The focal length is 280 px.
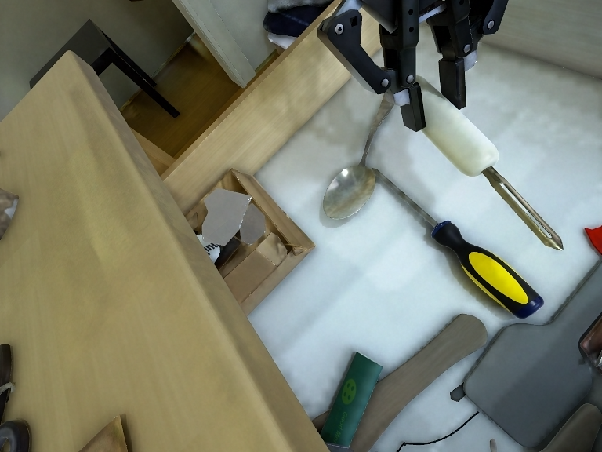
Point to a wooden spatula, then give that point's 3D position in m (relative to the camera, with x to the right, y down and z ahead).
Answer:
(404, 382), at (0.088, 0.134, 0.242)

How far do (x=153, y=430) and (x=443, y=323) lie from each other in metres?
0.23

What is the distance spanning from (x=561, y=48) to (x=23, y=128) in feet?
1.76

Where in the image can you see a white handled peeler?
(473, 150)

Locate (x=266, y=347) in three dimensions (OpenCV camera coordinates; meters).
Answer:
(-0.037, 0.131, 0.306)

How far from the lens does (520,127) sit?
0.29 m

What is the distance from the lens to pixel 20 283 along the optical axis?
7.29 inches

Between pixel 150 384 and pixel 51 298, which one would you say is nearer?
pixel 150 384

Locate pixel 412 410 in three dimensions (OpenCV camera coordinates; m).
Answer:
(0.094, 0.154, 0.238)

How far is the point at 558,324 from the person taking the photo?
217 millimetres

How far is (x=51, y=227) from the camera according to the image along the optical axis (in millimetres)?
194

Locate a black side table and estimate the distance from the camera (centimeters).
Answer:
(92, 42), 151.1 centimeters

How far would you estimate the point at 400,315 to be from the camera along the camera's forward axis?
26.7cm

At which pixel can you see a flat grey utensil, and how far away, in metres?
(536, 380), 0.211 metres

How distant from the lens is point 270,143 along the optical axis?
38.7cm

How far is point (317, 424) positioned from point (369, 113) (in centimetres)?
35.0

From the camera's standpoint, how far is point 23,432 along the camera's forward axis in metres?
0.13

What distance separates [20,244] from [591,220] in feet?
1.46

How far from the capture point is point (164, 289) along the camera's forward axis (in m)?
0.13

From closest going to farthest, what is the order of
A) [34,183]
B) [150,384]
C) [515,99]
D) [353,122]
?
1. [150,384]
2. [34,183]
3. [515,99]
4. [353,122]

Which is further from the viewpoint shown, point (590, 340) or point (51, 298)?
point (590, 340)

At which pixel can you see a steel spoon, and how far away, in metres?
(335, 205), 0.318 metres
